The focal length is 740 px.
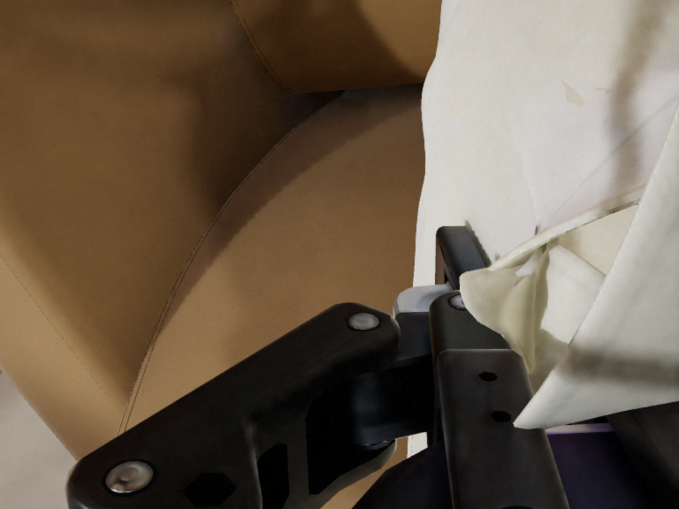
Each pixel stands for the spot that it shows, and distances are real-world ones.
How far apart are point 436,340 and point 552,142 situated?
1.37 inches

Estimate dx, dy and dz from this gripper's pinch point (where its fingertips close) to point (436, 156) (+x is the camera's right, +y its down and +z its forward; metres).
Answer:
(-0.004, -0.031, 0.040)

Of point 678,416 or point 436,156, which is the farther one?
point 436,156

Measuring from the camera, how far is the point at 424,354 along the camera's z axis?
0.12 metres

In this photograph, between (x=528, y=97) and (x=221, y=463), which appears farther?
(x=528, y=97)

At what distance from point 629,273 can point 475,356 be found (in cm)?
4.0

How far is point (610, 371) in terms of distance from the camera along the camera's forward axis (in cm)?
7.4

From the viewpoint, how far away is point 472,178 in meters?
0.16

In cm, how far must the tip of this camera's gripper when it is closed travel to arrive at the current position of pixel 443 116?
4.9

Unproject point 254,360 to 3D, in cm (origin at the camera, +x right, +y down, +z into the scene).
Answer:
(-1.3, 1.6, 10.9)

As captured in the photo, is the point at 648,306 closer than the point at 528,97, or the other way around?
the point at 648,306

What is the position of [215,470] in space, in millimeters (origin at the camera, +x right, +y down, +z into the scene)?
(-15, 26, 87)

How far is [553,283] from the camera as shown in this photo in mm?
103

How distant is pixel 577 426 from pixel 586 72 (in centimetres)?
4.8

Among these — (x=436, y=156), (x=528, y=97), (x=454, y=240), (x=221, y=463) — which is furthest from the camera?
(x=436, y=156)

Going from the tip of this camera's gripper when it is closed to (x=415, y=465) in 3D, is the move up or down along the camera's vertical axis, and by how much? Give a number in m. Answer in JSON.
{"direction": "down", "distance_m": 0.024}

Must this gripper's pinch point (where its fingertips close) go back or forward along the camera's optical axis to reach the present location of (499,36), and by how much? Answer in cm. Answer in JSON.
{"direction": "back", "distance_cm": 4.2}

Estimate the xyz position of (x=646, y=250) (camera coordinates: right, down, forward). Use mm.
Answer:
(27, 0, 63)

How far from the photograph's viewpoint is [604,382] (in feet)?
0.25

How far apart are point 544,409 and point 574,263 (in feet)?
0.08

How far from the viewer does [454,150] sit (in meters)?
0.18

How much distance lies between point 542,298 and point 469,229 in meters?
0.06

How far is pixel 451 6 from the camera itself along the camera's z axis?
35.8cm

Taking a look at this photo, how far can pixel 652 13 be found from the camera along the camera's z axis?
0.321 ft

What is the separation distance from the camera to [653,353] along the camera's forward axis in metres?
0.07

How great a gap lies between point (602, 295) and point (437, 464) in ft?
0.12

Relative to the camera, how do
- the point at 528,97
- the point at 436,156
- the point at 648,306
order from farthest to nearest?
the point at 436,156, the point at 528,97, the point at 648,306
